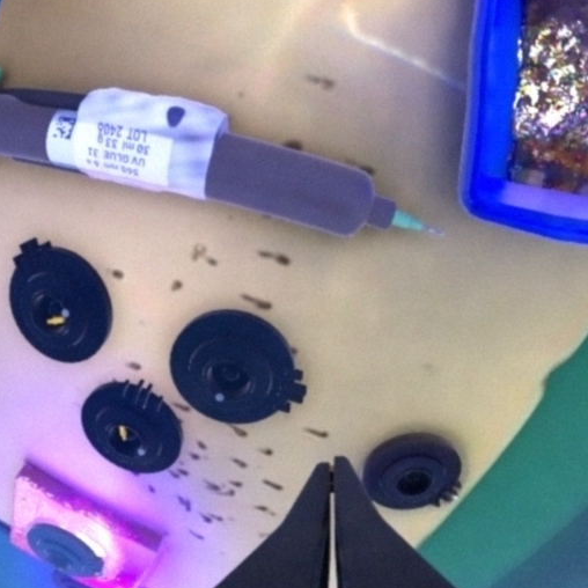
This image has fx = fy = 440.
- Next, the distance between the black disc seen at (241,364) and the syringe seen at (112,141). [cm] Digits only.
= 9.6
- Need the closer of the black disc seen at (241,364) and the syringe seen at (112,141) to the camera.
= syringe
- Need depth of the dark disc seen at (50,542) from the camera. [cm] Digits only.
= 22.0
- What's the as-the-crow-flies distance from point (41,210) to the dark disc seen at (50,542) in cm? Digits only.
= 20.4
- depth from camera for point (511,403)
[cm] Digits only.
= 18.6
